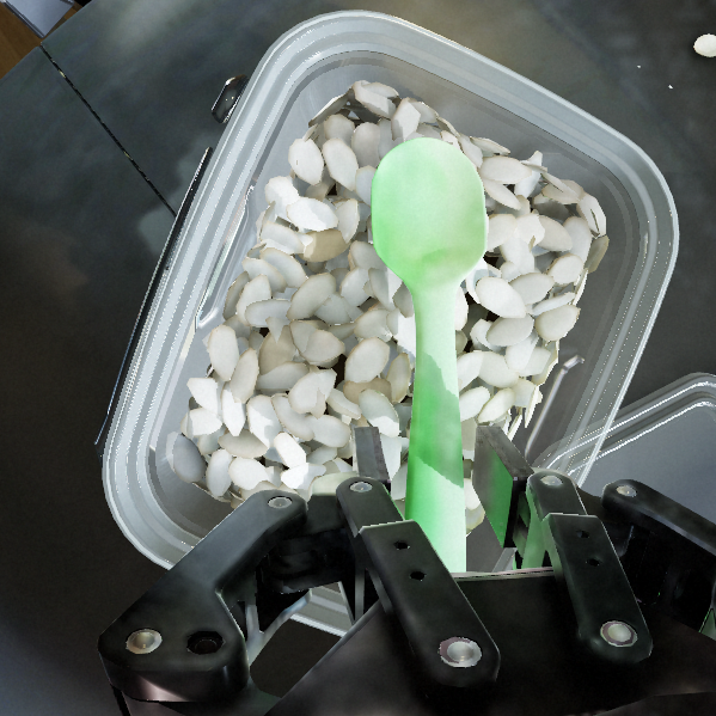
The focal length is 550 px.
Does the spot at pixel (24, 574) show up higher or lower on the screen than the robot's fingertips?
In the 2D image, the spot at pixel (24, 574) appears lower than the robot's fingertips.
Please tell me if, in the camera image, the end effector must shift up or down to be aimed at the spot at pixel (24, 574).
In my own camera frame, to point at the spot at pixel (24, 574) I have to go down.
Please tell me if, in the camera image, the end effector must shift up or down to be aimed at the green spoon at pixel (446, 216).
In my own camera frame, to point at the green spoon I have to go up.
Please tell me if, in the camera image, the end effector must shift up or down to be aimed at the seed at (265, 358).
In my own camera frame, to point at the seed at (265, 358) I have to go up.
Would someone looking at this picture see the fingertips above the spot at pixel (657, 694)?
Yes.
